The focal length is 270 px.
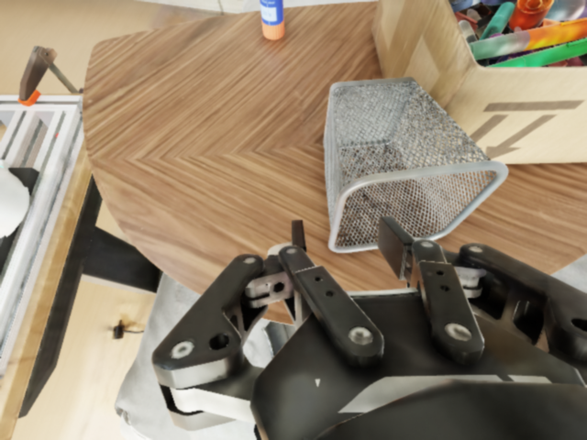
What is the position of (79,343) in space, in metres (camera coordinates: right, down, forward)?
(-0.849, 0.489, 1.064)

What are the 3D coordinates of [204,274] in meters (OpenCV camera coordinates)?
(-0.074, 0.045, 0.223)

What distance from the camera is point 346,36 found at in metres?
0.329

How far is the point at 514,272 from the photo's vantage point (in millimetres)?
100

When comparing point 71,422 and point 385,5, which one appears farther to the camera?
point 71,422

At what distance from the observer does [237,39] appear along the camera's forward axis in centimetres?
32.8

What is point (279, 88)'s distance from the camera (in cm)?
29.8

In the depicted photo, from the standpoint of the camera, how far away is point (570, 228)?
0.235 meters

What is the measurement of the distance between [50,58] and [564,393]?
2.565 feet

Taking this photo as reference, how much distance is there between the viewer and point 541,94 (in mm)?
178

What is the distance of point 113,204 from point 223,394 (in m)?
0.238

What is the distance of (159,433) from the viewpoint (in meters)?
0.624

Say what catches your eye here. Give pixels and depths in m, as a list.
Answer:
- orange-capped highlighter [579,26]: 0.216 m
- glue stick [274,27]: 0.314 m
- mesh basket [348,128]: 0.173 m

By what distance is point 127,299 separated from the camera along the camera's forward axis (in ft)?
3.710

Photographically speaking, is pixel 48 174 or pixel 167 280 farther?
pixel 167 280

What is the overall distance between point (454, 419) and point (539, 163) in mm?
323

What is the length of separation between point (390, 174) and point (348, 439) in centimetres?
12.6

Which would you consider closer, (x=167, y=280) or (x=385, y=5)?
(x=385, y=5)
